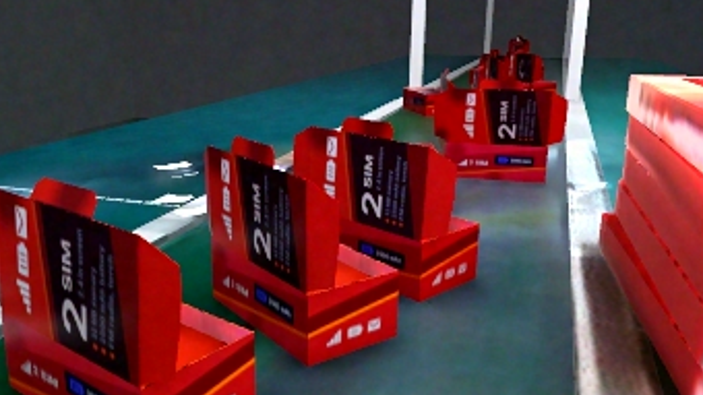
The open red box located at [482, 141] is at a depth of 97.8 centimeters.
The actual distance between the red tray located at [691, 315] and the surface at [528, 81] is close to 159.3 centimeters.
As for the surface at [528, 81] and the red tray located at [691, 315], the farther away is the surface at [528, 81].
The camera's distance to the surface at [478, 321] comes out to 52.9 centimeters.
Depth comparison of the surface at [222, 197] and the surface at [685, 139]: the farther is the surface at [222, 197].
